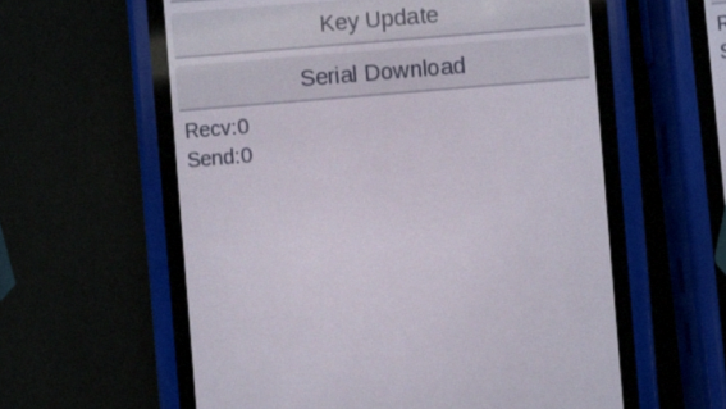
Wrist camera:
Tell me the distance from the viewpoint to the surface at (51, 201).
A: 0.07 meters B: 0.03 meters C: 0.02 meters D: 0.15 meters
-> D: 0.15 meters
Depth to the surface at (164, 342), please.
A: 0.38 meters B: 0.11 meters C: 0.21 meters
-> B: 0.11 meters
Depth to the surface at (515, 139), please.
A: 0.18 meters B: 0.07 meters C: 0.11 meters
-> C: 0.11 meters
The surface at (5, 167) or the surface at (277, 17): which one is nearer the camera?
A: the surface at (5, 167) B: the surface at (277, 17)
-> B: the surface at (277, 17)
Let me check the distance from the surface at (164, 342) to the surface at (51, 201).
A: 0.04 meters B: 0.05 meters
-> B: 0.05 meters
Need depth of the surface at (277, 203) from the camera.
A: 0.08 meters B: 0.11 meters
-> B: 0.11 meters
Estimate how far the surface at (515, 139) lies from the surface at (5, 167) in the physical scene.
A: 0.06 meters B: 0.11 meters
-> B: 0.11 meters
